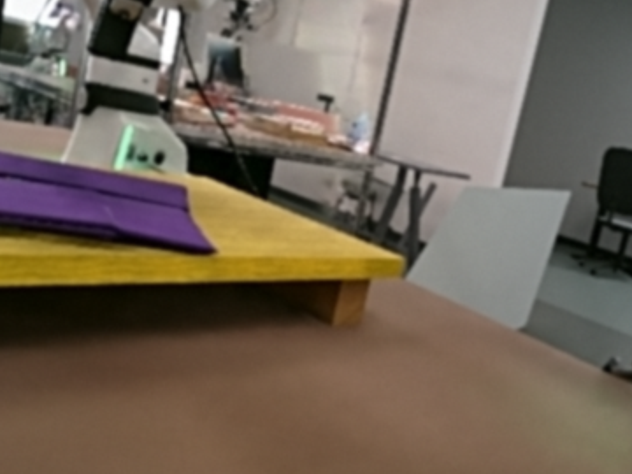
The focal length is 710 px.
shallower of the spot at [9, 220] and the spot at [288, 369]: The spot at [9, 220]
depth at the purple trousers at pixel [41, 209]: 50.0 cm
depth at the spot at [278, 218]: 76.6 cm
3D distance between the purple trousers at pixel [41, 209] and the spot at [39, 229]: 1.8 cm
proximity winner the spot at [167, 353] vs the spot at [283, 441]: The spot at [283, 441]
